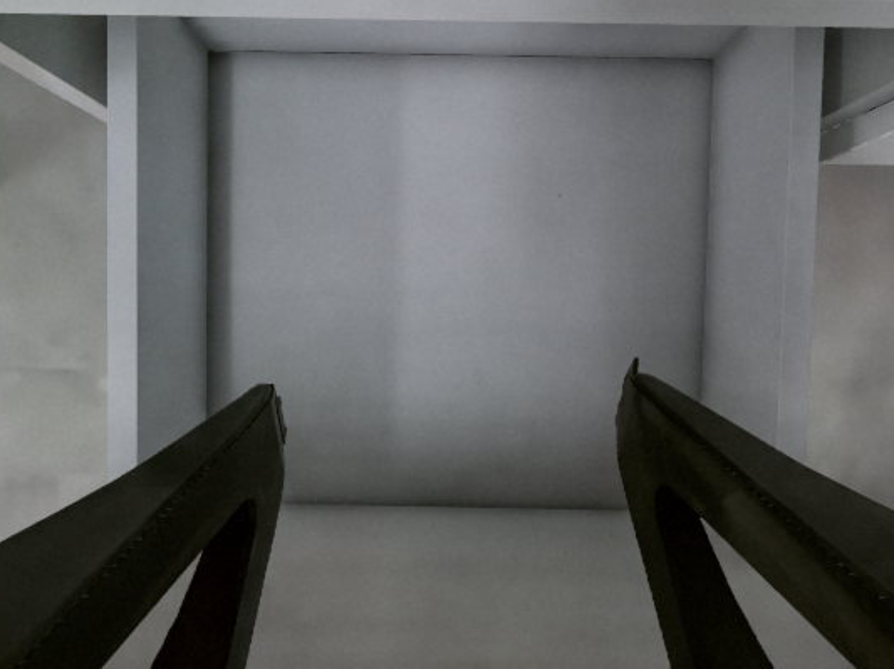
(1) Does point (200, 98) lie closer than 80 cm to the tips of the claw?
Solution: Yes
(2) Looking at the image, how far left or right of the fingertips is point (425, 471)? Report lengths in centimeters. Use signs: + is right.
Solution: -1.1
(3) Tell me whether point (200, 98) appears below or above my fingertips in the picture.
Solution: Above
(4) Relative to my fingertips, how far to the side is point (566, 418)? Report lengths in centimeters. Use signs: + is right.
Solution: 8.1
